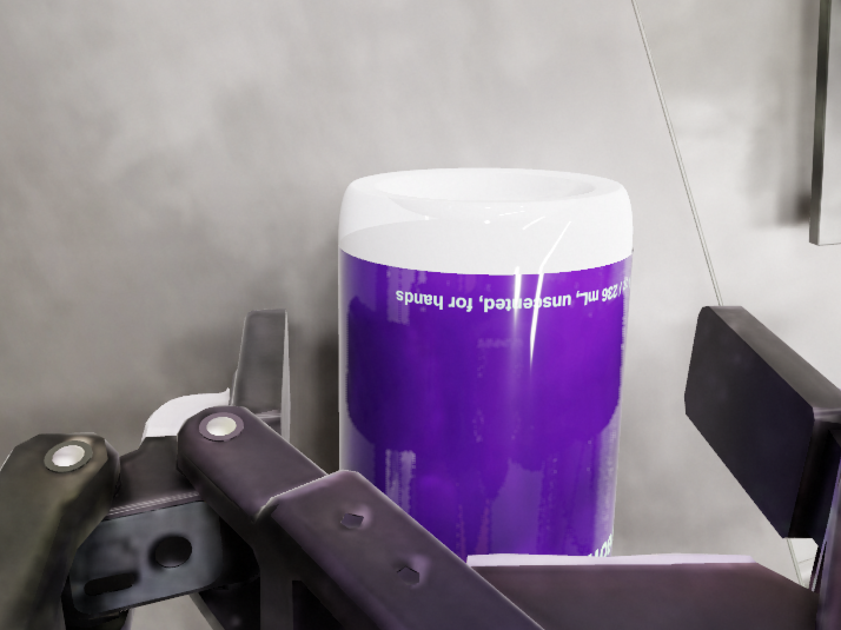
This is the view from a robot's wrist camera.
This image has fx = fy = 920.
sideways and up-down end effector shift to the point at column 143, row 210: 6.3 cm to the left and 2.0 cm up
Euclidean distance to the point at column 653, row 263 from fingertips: 3.8 cm
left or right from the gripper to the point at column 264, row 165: left
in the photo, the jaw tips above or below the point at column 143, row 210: below
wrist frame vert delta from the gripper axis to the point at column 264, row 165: 2.8 cm up
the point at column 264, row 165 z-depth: 17.3 cm
